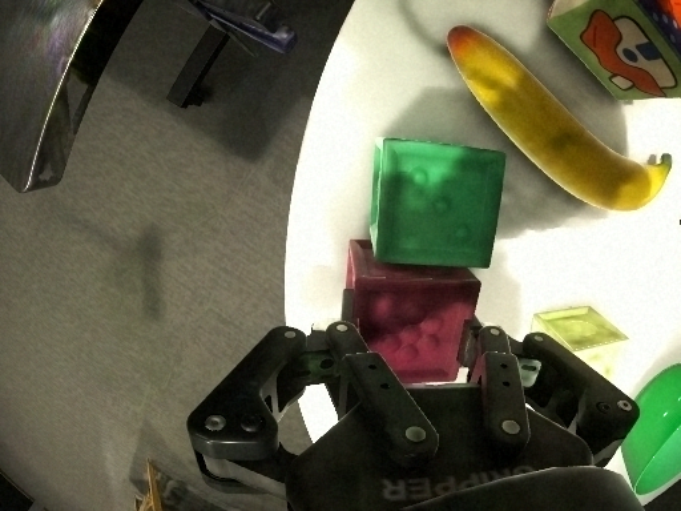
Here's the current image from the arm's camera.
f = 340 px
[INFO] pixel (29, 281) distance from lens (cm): 108.2
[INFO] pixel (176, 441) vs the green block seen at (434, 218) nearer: green block seen at (434, 218)
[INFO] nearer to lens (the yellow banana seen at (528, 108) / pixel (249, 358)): pixel (249, 358)
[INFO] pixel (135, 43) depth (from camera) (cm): 79.3
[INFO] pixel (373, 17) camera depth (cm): 15.8
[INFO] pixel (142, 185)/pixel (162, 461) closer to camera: pixel (142, 185)
